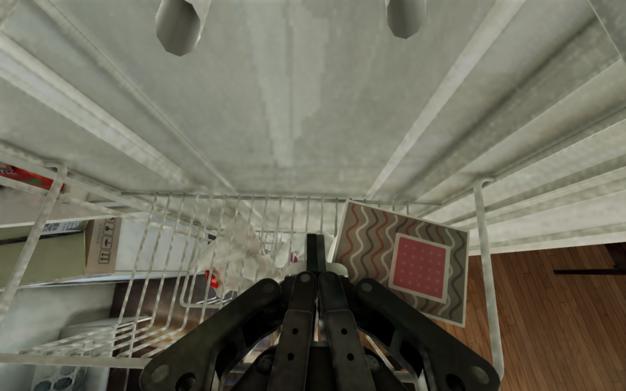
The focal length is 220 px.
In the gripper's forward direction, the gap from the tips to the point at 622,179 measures 2.6 centimetres.
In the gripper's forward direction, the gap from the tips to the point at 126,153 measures 1.3 centimetres.
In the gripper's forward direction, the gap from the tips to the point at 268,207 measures 10.5 centimetres.
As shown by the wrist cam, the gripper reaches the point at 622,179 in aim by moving up.
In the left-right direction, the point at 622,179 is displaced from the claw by 23.4 centimetres right.
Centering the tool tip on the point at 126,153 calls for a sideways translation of 12.5 centimetres left.
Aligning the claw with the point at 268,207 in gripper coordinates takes 5.8 centimetres left and 3.0 centimetres down.
